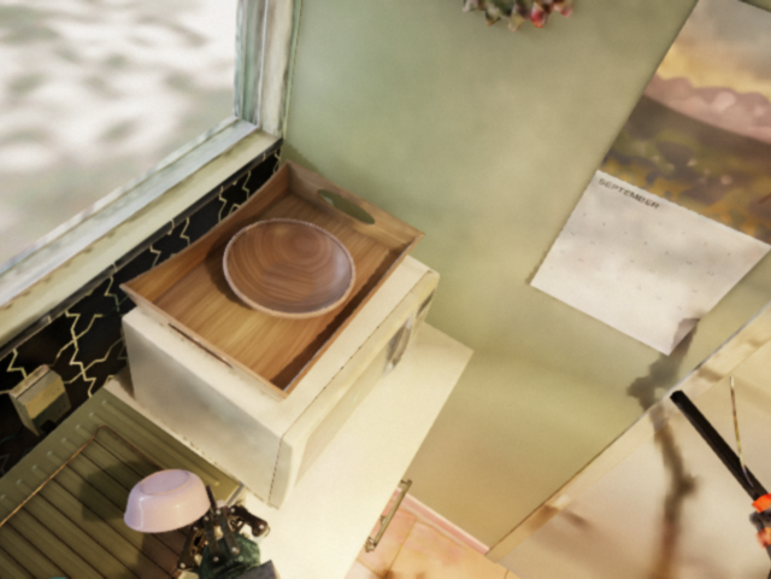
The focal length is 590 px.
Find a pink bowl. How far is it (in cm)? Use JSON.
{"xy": [177, 493], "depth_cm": 78.0}
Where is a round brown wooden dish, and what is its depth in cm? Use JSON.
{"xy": [316, 280], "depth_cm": 116.5}
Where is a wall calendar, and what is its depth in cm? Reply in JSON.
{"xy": [689, 139], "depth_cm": 94.6}
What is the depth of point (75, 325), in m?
1.09
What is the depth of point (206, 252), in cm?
117.3
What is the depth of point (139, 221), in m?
1.18
